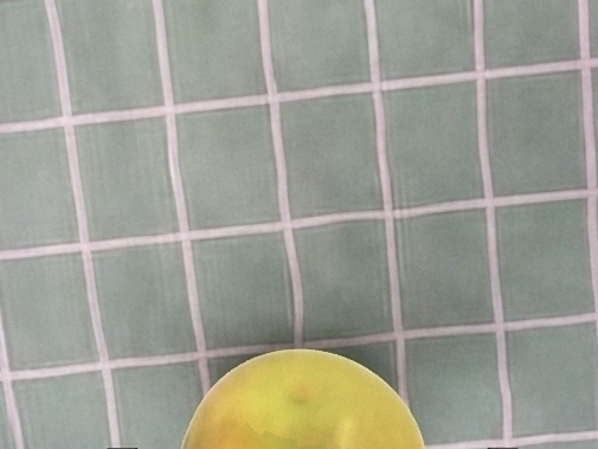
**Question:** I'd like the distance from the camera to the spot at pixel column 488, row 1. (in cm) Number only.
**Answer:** 18.8

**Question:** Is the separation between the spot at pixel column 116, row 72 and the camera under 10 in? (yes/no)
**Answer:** yes

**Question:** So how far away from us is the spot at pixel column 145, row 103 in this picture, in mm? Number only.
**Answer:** 196

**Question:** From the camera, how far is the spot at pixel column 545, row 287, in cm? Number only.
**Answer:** 19.8

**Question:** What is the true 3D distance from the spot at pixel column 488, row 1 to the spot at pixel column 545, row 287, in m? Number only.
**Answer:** 0.107

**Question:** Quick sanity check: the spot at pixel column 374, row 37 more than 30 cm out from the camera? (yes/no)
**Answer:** no

